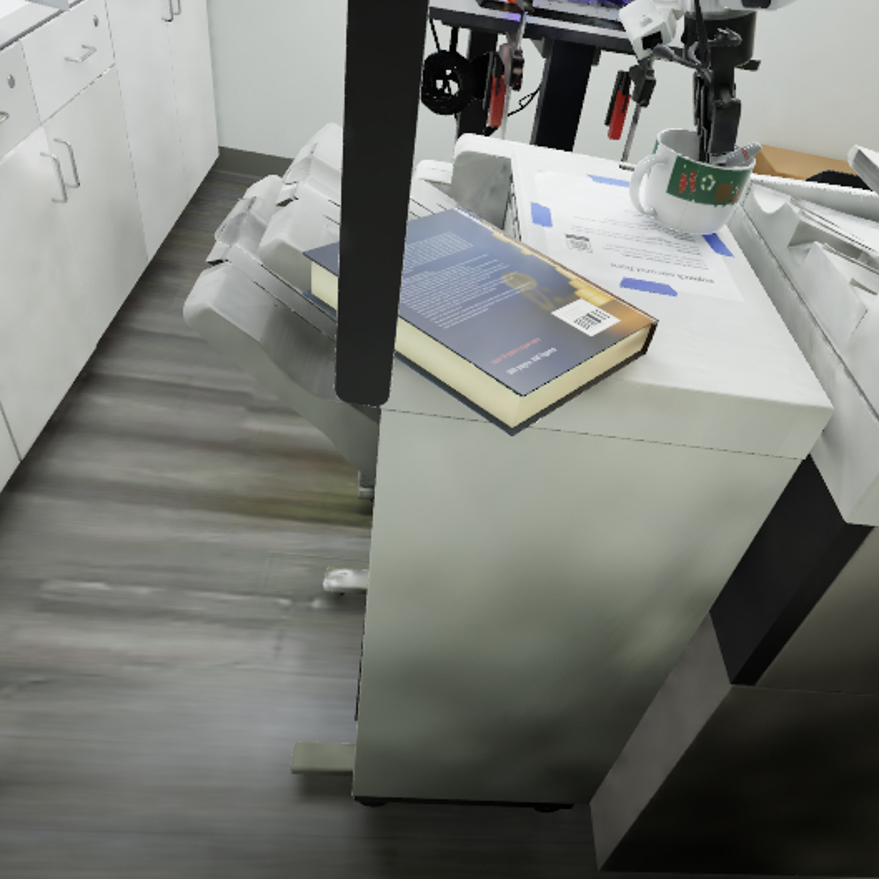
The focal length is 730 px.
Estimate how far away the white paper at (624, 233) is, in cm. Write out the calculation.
Physical size ≈ 24.6 cm
Edge pixels: (531, 217), (732, 253)
Size in the image = √((732 - 531)² + (253 - 217)²) = 204 px
Depth = focal length × physical size / size in the image = 730 × 24.6 / 204 = 88.0 cm
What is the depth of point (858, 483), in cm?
64.3
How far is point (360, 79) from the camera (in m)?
0.289
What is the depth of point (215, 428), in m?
1.906
